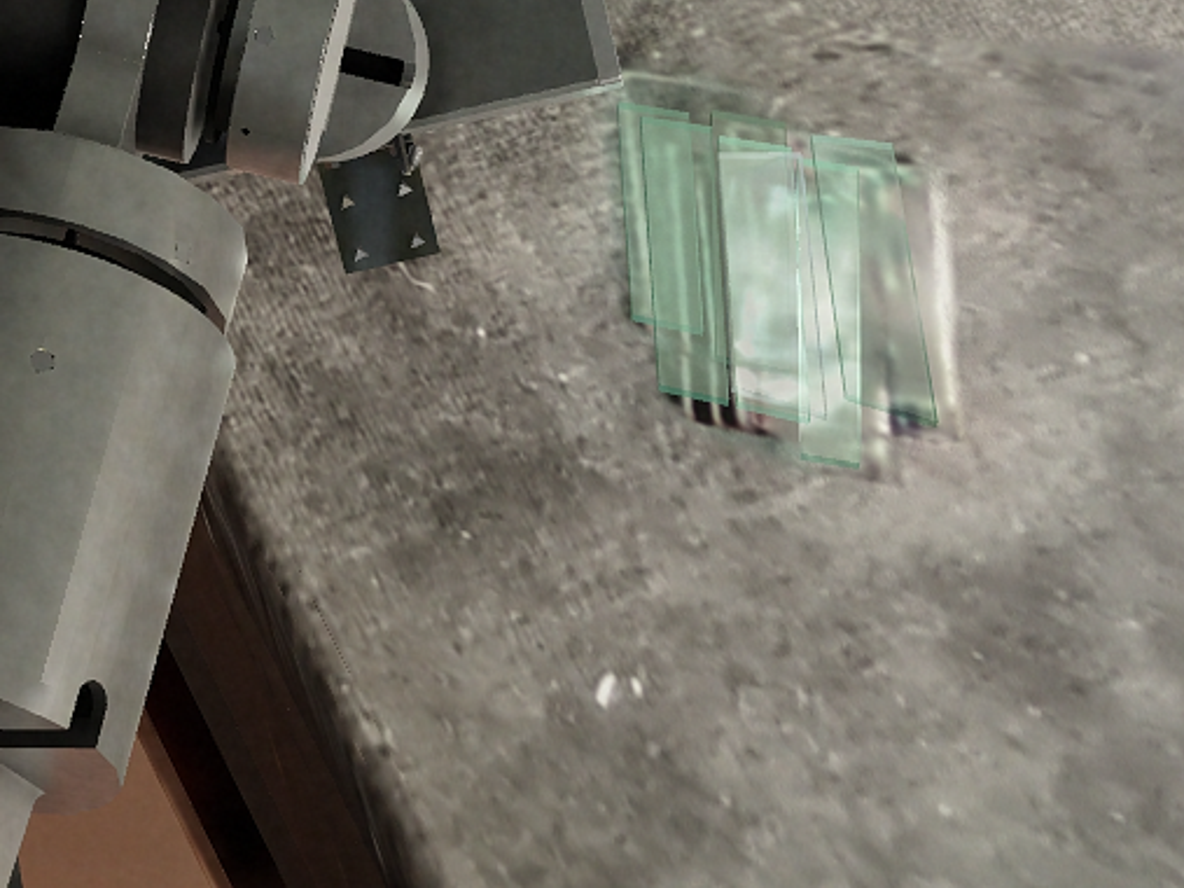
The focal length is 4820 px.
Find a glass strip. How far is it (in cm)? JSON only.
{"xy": [790, 358], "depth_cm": 155.2}
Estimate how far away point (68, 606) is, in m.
1.02
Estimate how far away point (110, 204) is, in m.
1.06
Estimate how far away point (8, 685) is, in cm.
101.2
